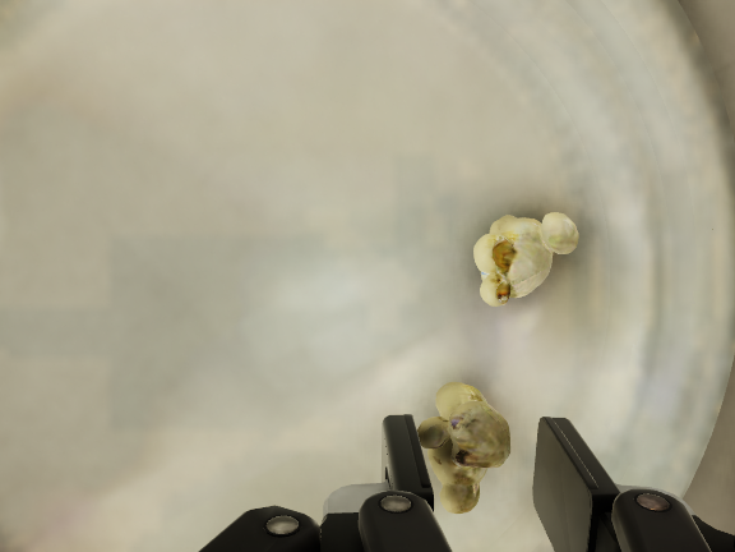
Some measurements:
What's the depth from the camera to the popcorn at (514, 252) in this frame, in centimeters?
17.1 centimeters.
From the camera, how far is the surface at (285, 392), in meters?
0.182 meters.
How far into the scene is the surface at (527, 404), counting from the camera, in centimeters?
19.4 centimeters.
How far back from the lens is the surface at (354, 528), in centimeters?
12.4 centimeters.
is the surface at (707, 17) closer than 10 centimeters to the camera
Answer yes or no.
No.
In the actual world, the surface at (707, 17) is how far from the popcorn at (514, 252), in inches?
2.9 inches.
